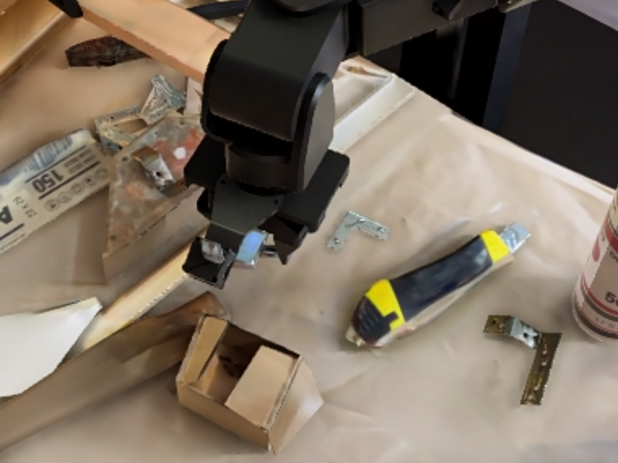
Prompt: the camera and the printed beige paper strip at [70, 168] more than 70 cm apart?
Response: Yes

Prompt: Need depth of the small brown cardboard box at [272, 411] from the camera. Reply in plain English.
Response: Approximately 86.6 cm.

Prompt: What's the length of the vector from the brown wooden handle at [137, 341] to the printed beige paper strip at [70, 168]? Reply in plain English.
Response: Close to 18.3 cm.

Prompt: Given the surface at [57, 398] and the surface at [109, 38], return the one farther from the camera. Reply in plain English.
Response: That's the surface at [109, 38].

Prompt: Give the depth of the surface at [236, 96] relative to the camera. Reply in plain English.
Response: I'd say 77.3 cm.

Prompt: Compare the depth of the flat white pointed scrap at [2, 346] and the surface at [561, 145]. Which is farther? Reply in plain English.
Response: The surface at [561, 145] sits farther back.

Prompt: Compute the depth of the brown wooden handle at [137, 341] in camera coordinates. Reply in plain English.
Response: I'd estimate 91.2 cm.

